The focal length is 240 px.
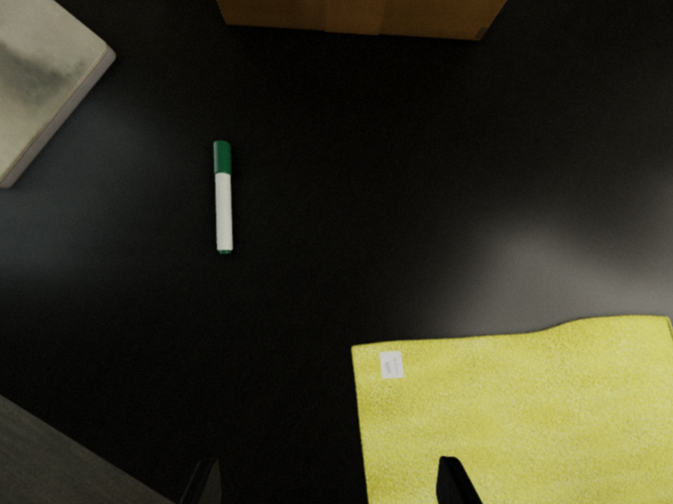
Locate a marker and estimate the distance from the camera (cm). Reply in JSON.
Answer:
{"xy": [224, 239], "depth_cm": 26.1}

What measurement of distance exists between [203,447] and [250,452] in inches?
2.12

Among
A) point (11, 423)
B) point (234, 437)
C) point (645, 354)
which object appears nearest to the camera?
point (234, 437)

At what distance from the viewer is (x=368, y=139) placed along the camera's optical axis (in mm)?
296

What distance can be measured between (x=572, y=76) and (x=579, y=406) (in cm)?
39.6

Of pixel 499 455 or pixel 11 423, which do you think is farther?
pixel 11 423

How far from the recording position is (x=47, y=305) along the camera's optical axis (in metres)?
0.259

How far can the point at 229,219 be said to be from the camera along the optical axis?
0.267 metres

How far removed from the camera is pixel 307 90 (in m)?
0.295

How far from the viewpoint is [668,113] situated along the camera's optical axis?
323mm

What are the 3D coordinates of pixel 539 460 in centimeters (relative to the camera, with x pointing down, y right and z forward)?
(22.8, 21.8, 28.7)

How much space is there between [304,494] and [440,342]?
22.6 cm

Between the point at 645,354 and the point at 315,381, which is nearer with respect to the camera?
the point at 315,381

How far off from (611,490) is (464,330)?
226mm

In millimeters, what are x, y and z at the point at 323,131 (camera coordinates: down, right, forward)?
(-152, -21, 293)

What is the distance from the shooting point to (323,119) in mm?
294

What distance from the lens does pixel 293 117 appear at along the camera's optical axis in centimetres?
29.2

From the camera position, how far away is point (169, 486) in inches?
10.20
